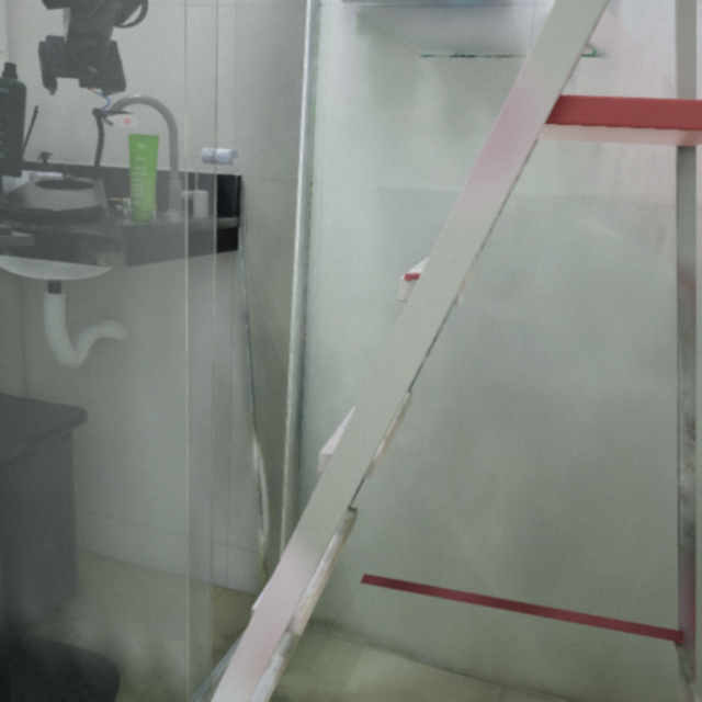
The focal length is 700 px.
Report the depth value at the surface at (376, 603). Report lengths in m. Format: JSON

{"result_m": 1.61}

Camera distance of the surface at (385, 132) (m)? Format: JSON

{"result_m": 1.38}

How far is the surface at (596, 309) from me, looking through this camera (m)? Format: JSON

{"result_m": 1.32}

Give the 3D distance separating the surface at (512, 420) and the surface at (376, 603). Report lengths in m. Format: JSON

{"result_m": 0.55}

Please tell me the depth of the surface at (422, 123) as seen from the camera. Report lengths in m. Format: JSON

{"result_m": 1.35}

